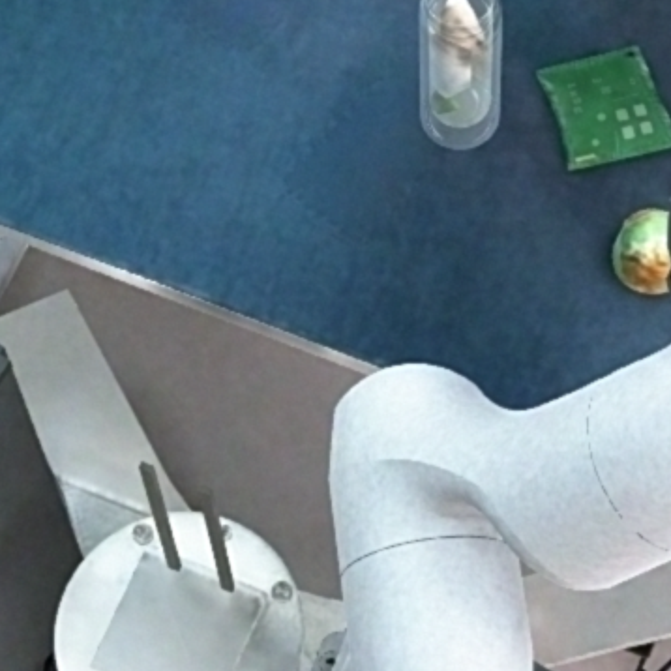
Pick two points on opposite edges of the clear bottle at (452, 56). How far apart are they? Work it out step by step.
True size ≈ 6.1 cm
Opposite edges: (420, 56), (499, 56)
Size in pixels = 499 - 420 = 79 px
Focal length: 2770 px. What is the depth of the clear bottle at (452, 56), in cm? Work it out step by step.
Depth = focal length · true size / size in pixels = 2770 · 6.1 / 79 = 213.9 cm
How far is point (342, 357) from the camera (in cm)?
214.1
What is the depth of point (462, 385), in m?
1.724
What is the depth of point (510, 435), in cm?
161.9
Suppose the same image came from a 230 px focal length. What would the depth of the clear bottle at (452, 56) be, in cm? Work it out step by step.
Depth = focal length · true size / size in pixels = 230 · 6.1 / 79 = 17.8 cm
